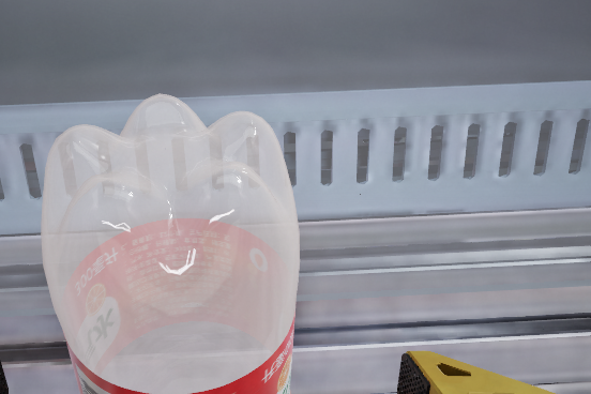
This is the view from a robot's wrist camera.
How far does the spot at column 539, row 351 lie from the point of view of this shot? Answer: 199mm.
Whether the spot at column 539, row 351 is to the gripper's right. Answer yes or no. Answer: Yes.
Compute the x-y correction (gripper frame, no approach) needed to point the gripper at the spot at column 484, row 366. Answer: Right by 94mm, then down by 56mm.
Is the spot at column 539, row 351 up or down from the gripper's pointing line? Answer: Down.
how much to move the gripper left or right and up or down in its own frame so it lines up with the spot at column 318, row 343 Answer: Right by 35mm, then down by 49mm.
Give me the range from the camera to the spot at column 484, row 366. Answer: 201mm.
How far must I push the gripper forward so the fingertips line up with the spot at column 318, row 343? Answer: 59mm.
